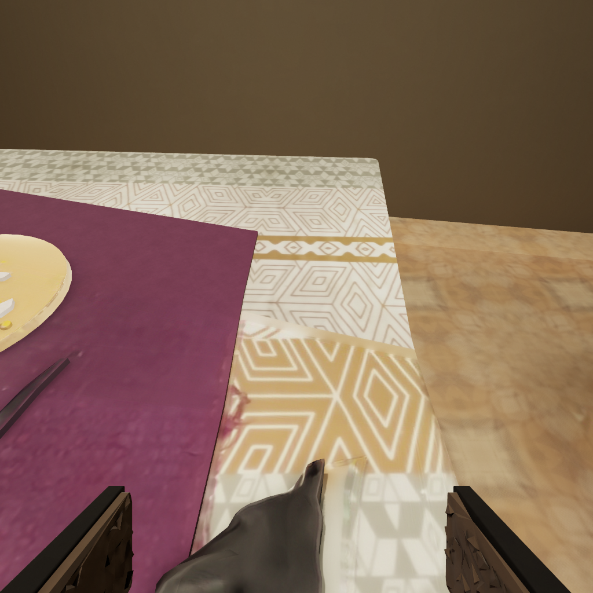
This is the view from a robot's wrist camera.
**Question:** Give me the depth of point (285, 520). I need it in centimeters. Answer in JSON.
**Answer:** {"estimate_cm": 19.9}

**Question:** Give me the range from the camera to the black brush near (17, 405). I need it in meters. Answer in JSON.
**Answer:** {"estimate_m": 0.254}

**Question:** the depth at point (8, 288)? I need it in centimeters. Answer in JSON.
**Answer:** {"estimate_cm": 34.0}

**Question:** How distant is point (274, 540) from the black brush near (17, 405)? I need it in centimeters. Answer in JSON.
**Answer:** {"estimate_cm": 20.2}

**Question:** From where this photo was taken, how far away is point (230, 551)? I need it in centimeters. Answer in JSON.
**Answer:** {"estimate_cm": 18.9}

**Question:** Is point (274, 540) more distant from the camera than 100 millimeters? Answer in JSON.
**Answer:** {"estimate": true}

